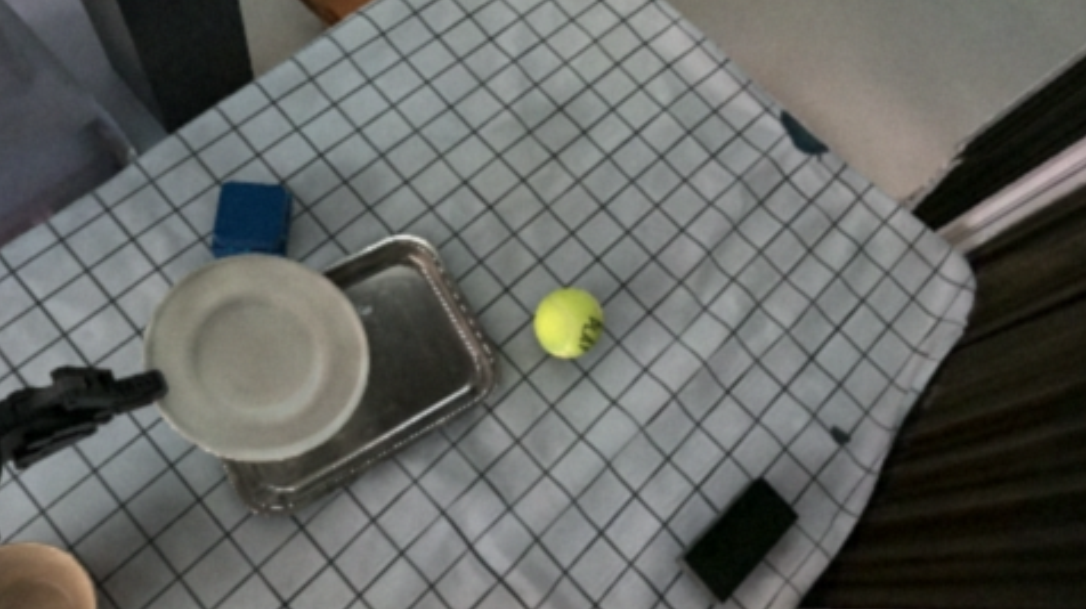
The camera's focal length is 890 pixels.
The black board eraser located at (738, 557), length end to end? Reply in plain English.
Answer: Probably 116 mm.
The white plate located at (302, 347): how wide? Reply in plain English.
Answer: Around 181 mm across.
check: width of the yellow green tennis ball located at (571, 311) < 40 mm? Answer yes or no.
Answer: No.
